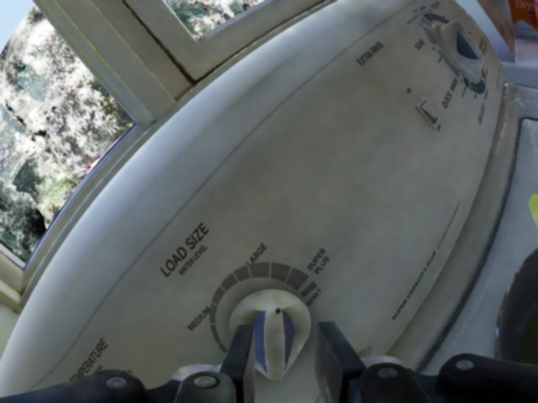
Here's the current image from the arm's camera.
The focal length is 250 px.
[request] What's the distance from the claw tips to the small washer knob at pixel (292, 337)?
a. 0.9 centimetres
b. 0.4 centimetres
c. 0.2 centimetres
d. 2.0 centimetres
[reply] d
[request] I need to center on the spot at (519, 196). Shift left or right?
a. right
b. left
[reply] a
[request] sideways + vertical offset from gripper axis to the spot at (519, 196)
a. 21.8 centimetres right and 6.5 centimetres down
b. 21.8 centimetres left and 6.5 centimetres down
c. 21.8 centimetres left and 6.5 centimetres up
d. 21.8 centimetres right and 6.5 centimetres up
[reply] d
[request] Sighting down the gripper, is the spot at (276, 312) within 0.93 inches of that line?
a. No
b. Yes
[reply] b
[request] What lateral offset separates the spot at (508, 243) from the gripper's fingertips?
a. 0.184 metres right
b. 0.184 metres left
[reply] a
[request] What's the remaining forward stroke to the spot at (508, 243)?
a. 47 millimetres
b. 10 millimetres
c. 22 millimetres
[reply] a
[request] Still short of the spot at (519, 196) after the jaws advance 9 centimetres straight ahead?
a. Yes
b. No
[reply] b
